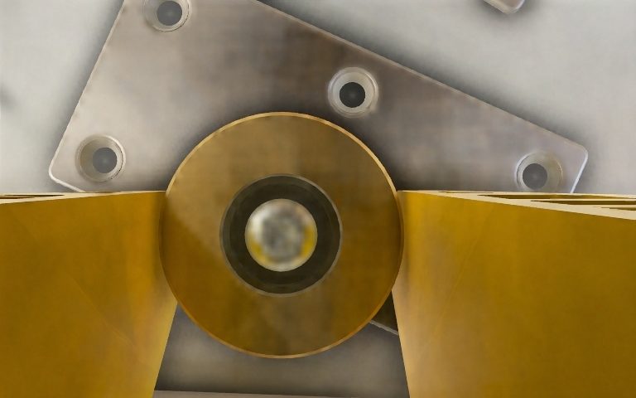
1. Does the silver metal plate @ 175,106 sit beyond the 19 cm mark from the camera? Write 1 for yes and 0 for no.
0
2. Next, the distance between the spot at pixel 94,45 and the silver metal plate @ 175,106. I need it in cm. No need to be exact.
2
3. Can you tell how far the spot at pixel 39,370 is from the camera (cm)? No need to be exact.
4
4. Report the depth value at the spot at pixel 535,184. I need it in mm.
91
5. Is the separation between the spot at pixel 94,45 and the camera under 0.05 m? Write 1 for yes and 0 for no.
0
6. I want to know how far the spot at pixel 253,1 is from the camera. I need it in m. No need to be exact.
0.08
